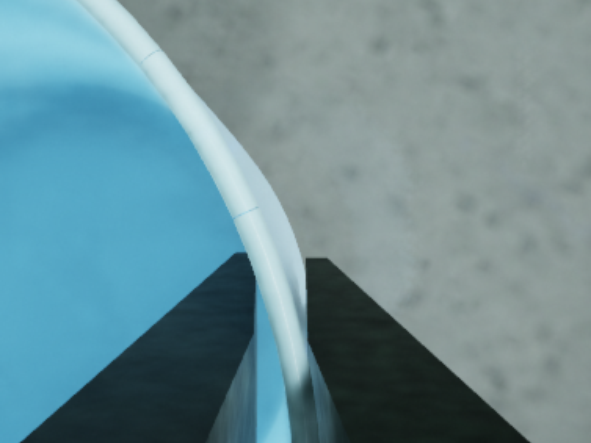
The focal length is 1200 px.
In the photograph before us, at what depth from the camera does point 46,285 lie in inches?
5.99

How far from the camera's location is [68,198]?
0.497 ft

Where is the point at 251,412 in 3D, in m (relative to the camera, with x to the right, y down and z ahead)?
(-0.003, 0.011, 0.071)

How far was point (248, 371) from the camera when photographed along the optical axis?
69mm

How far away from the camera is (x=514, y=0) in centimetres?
18.4

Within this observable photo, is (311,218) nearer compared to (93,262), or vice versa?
(93,262)

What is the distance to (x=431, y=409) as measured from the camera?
6.0 centimetres

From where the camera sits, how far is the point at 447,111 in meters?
0.187

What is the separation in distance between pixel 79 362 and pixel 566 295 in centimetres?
7.8

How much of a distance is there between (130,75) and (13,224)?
0.034 meters

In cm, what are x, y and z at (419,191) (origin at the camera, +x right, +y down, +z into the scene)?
(1.9, -0.5, 18.8)

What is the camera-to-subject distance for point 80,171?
15.1 centimetres

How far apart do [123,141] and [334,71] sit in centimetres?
4.9

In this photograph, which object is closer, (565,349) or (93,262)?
(93,262)

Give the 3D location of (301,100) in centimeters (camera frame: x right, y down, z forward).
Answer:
(0.1, -1.9, 18.9)

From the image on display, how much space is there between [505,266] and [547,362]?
0.054 ft

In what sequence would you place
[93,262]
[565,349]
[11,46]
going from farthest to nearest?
[565,349] → [93,262] → [11,46]

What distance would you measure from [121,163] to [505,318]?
0.070 meters

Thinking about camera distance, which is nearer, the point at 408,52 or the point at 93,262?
the point at 93,262

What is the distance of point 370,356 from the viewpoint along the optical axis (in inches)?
2.63

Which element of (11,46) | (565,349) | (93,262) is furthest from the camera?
(565,349)

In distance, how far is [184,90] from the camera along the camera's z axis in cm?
6.7

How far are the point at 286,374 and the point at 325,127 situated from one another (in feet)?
0.411
